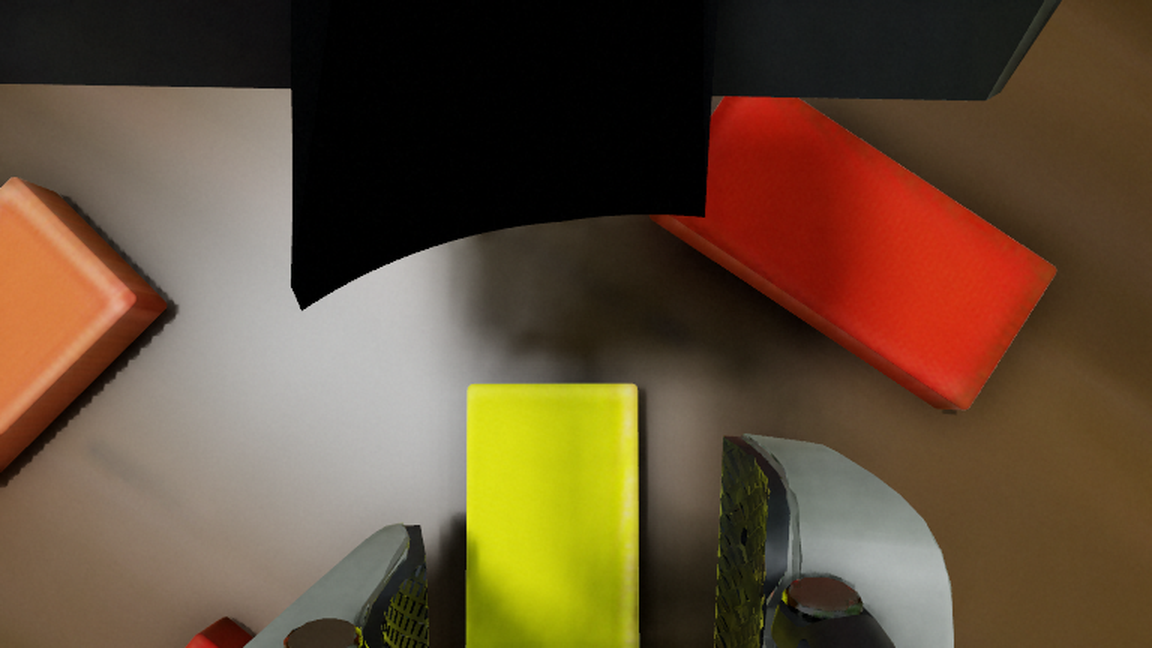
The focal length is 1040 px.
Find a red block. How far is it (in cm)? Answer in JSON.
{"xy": [851, 255], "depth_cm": 17.3}
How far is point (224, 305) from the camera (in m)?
0.186
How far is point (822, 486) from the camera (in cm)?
12.0
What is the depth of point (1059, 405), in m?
0.186
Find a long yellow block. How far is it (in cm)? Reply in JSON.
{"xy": [543, 440], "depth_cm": 17.0}
